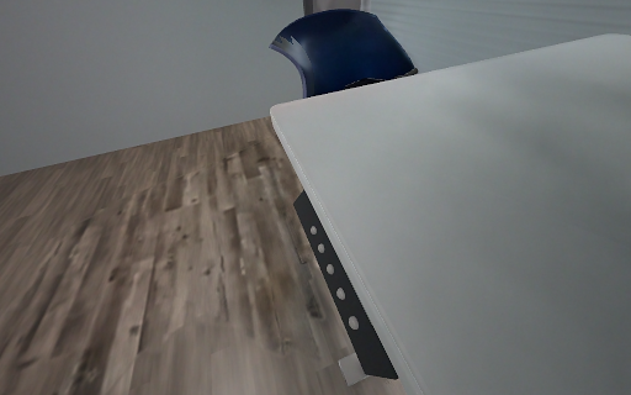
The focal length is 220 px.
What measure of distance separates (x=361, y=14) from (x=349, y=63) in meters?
0.160

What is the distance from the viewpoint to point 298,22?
25.79 inches

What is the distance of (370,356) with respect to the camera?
11.7 centimetres

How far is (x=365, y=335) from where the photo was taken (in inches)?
4.74

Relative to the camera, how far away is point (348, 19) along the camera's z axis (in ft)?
2.430

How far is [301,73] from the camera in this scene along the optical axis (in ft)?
2.235

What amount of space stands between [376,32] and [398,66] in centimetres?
14.0

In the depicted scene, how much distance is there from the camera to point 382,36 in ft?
2.610

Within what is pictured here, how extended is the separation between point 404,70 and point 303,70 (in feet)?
1.320

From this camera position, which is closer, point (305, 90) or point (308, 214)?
point (308, 214)

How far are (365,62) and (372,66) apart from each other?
0.032 metres

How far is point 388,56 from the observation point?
0.839 metres

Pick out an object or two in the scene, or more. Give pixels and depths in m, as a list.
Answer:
- dark grey strip (366, 349): 0.120 m

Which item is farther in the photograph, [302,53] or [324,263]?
[302,53]

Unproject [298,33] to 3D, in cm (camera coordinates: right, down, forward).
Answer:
(-5.0, -49.0, 67.4)

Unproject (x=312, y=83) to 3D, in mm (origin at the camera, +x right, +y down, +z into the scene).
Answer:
(-11, -391, 772)

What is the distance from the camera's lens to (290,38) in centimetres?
64.7

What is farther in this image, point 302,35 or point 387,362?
point 302,35
